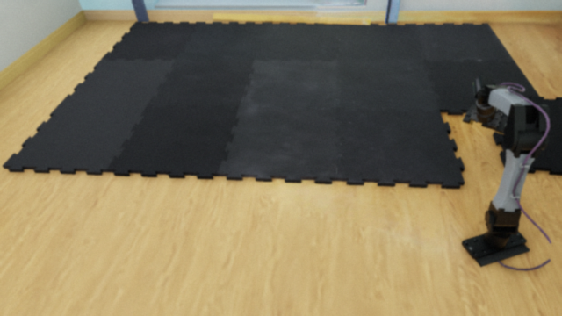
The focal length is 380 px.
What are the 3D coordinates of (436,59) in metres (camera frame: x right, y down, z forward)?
(0.874, -0.554, 2.149)

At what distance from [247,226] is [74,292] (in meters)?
0.584

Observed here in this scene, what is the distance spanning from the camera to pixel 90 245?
4.398 ft

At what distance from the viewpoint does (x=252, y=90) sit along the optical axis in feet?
6.569

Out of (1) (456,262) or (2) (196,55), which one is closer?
(1) (456,262)

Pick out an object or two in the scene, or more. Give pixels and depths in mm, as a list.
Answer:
- black floor tiles [404, 89]: 1936 mm

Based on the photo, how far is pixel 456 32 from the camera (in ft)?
7.837

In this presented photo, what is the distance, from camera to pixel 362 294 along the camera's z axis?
1155mm

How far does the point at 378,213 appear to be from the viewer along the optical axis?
1.380 meters

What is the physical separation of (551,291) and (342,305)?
2.035 feet

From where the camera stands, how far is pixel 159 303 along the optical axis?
116.7cm

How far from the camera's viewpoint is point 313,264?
4.064ft

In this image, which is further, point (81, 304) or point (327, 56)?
point (327, 56)

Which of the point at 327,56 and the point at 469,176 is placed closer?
the point at 469,176

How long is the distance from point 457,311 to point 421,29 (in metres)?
1.879

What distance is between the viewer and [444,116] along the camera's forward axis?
1785 millimetres

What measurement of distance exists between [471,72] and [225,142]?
1.355 metres

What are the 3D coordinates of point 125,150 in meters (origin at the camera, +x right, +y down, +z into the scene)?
(-0.688, -0.033, 1.691)
